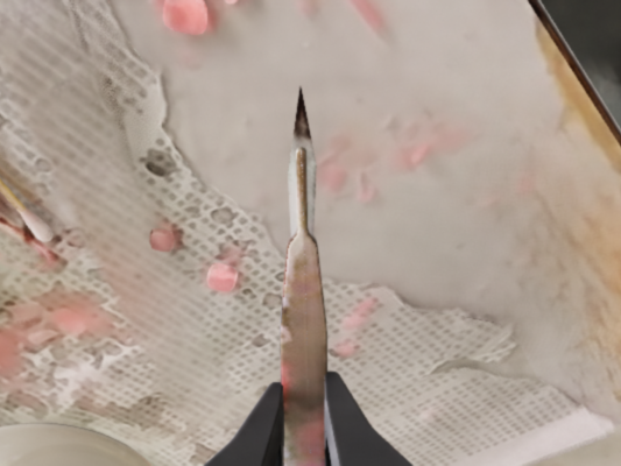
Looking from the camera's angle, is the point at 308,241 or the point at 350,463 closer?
the point at 350,463

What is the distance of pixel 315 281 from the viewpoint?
0.13m

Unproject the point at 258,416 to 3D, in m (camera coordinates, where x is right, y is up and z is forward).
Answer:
(-0.011, -0.038, 0.132)

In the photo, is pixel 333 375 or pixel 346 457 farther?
pixel 333 375

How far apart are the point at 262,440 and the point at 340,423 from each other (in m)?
0.01

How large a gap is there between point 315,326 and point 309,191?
3.4 cm

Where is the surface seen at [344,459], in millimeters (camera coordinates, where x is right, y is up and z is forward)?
(6, -38, 106)

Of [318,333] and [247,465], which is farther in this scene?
[318,333]

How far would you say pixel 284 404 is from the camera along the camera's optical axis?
154mm

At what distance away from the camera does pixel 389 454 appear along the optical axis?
4.23 inches

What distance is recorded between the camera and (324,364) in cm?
14.7

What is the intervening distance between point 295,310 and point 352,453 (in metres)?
0.04

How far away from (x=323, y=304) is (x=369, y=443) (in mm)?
34

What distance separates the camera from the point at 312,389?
0.497ft

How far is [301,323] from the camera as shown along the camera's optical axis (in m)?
0.14

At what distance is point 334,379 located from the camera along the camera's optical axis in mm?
146

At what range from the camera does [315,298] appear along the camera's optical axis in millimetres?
135
